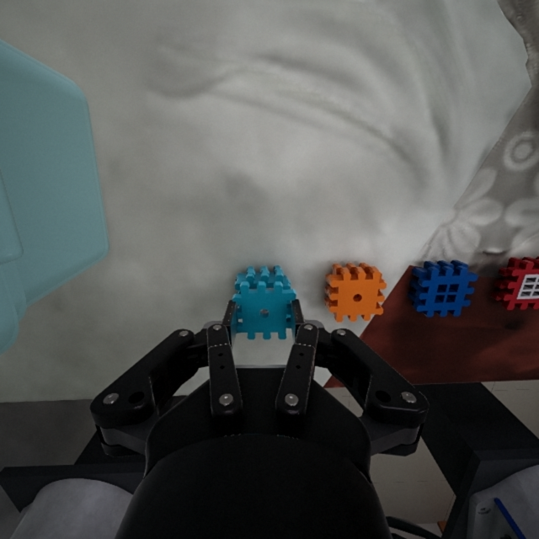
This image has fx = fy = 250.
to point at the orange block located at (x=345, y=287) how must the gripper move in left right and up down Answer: 0.070 m to the right and 0.009 m up, then it's aligned.
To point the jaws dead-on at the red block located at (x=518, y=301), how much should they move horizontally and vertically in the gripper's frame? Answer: To center the red block located at (x=518, y=301) on the tool axis, the gripper moves 0.239 m to the right and 0.012 m down.
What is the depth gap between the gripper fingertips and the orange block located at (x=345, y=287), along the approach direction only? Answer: 0.020 m more.
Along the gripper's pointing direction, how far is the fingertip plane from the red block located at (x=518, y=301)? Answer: 0.035 m from the fingertips.
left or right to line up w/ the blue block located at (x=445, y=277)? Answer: Right, no doubt.
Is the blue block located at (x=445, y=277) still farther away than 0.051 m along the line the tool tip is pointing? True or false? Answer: False
